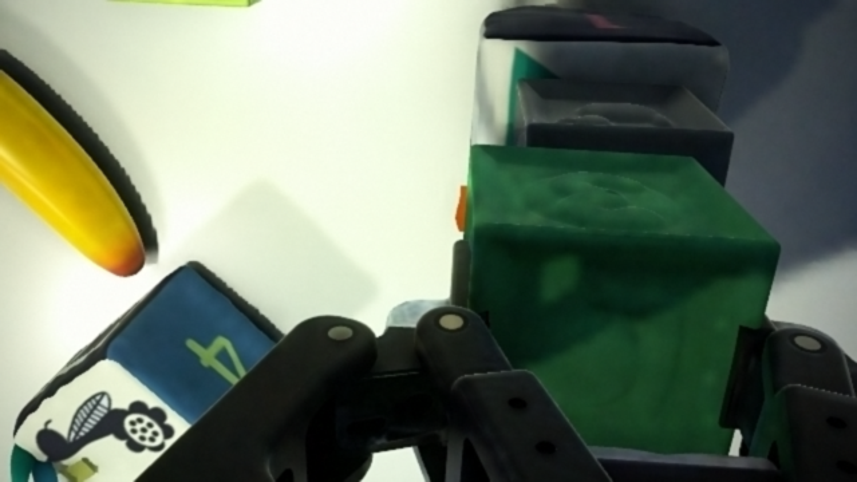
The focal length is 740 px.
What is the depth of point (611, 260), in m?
0.133
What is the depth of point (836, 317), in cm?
35.7
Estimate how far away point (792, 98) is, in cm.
31.5
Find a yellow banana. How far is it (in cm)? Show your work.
Position in the image: (30, 143)
Edges: (30, 210), (86, 154)
Size in the image = sqrt((86 - 30)^2 + (210 - 154)^2) = 79 px
Actual size ≈ 3.5 cm
Distance from the camera = focal length * actual size / size in the image = 740 * 3.5 / 79 = 32.8 cm
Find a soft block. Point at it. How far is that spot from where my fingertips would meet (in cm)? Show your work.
Where the fingertips would meet: pixel (577, 281), depth ≈ 17.3 cm
Soft block: pixel (616, 43), depth ≈ 23.7 cm
Ahead = object depth - fingertip depth = 23.7 - 17.3 = 6.4 cm
Right of the fingertips ≈ 2.5 cm
Down from the fingertips ≈ -7.3 cm
Total distance = sqrt(ahead^2 + right^2 + down^2) = sqrt(6.4^2 + 2.5^2 + (-7.3)^2) = 10.0 cm
